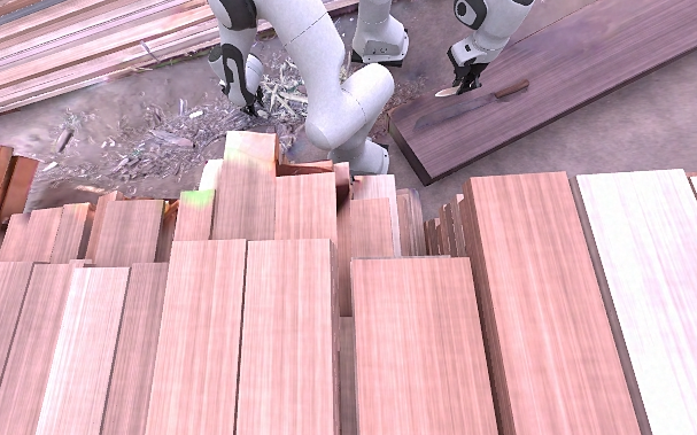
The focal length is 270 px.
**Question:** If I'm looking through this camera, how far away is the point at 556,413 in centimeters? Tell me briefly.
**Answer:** About 34.3 cm.

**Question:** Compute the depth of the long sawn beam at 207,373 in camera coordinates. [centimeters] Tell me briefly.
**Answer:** Approximately 34.8 cm.

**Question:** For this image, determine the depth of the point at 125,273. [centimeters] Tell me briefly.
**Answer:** Somewhere near 46.2 cm.

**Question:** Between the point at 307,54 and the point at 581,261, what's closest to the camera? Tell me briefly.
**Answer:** the point at 581,261

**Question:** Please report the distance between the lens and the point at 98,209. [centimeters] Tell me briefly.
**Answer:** That's 60.5 cm.

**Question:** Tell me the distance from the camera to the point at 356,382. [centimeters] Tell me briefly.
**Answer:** Estimated at 40.0 cm.

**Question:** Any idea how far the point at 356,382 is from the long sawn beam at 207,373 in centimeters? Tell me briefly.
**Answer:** About 21.0 cm.

